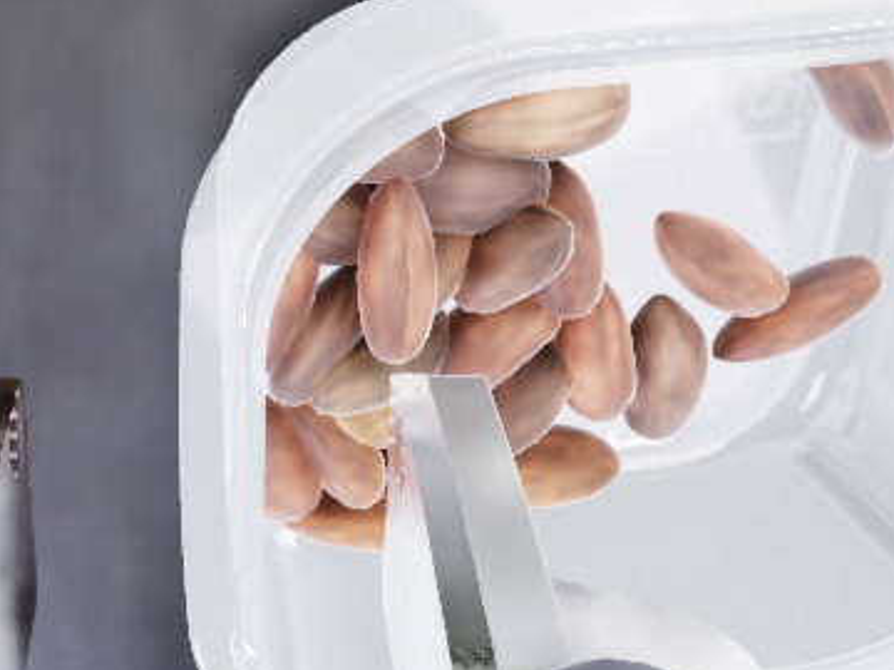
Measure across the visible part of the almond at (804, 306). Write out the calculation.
Real size ≈ 1.9 cm
Endpoints: (713, 352), (881, 268)
Size in pixels = √((881 − 713)² + (352 − 268)²) = 188 px
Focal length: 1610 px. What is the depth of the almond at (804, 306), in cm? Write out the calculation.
Distance from the camera = focal length × real size ÷ size in pixels = 1610 × 1.9 ÷ 188 = 16.3 cm
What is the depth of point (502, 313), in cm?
16.3
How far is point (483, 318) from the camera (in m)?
0.16
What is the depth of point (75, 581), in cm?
18.9
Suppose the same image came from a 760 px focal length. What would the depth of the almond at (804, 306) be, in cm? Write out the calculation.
Distance from the camera = focal length × real size ÷ size in pixels = 760 × 1.9 ÷ 188 = 7.7 cm
